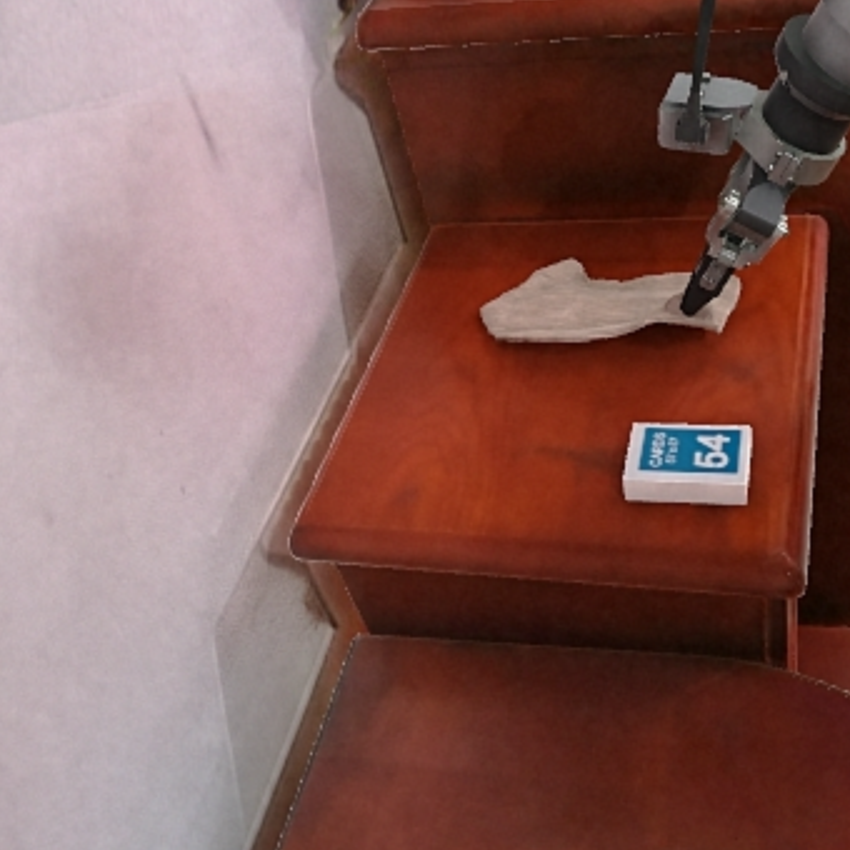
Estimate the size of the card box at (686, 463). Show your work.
Actual span ≈ 7.9 cm
Edge pixels: (625, 462), (749, 465)
Span in the image = √((749 - 625)² + (465 - 462)²) = 124 px
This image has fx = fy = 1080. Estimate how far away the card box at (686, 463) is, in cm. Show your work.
Depth = focal length · actual span / span in the image = 1080 · 7.9 / 124 = 68.8 cm
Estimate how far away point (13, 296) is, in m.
0.567
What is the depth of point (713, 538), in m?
0.668
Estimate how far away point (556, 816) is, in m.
0.708
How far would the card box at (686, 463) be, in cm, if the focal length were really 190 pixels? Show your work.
Depth = focal length · actual span / span in the image = 190 · 7.9 / 124 = 12.1 cm
